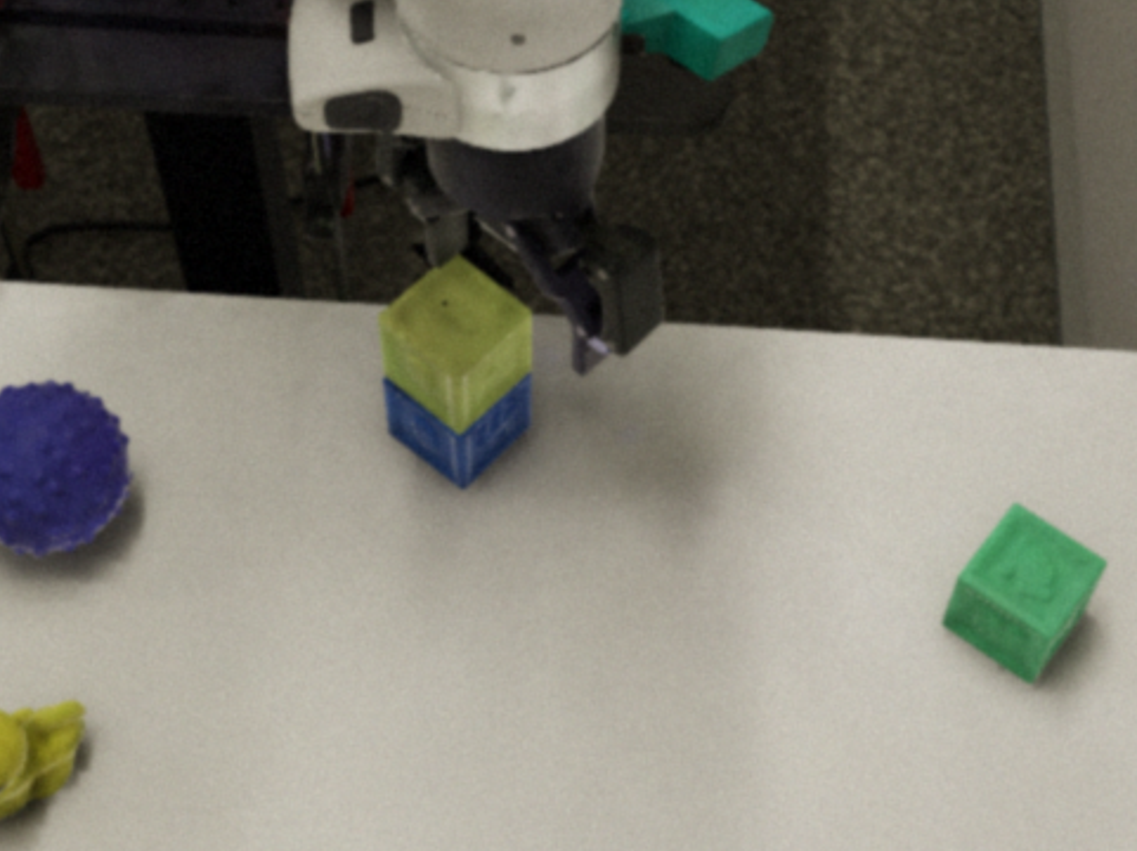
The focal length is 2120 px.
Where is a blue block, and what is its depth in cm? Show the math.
Position in the image: (504, 421)
Edge pixels: (390, 433), (526, 429)
Span in pixels = sqrt((526 - 390)^2 + (433 - 429)^2) = 136 px
Real span: about 7.1 cm
Depth = focal length * real span / span in pixels = 2120 * 7.1 / 136 = 110.7 cm
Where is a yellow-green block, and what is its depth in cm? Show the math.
Position in the image: (424, 336)
Edge pixels: (406, 290), (508, 392)
Span in pixels = sqrt((508 - 406)^2 + (392 - 290)^2) = 144 px
Real span: about 7.5 cm
Depth = focal length * real span / span in pixels = 2120 * 7.5 / 144 = 110.4 cm
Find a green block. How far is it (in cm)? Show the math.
Position in the image: (991, 603)
Edge pixels: (981, 652), (1063, 532)
Span in pixels = sqrt((1063 - 981)^2 + (652 - 532)^2) = 145 px
Real span: about 7.4 cm
Depth = focal length * real span / span in pixels = 2120 * 7.4 / 145 = 108.2 cm
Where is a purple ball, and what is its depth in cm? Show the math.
Position in the image: (43, 483)
Edge pixels: (29, 383), (50, 550)
Span in pixels = sqrt((50 - 29)^2 + (550 - 383)^2) = 168 px
Real span: about 8.1 cm
Depth = focal length * real span / span in pixels = 2120 * 8.1 / 168 = 102.2 cm
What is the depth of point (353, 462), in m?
1.103
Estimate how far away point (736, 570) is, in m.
1.082
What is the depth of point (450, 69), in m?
0.798
